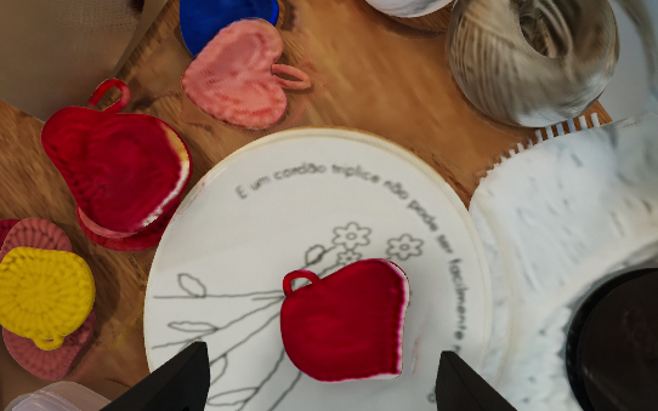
The scene depth at the small yellow crocheted heart located at (58, 300) is 0.178m.
In this image, the depth of the red crocheted heart located at (319, 323) is roughly 0.173m.
The z-distance from the camera to pixel (215, 58) is 0.190m.
Comparing the twine ball located at (526, 61) with pixel (447, 195), the nearer to the camera is the twine ball located at (526, 61).
Going straight from the small yellow crocheted heart located at (58, 300) to the red crocheted heart located at (319, 323) covers 0.111m.
The depth of pixel (495, 252) is 0.190m.
Pixel (33, 72) appears at a camera distance of 0.184m.
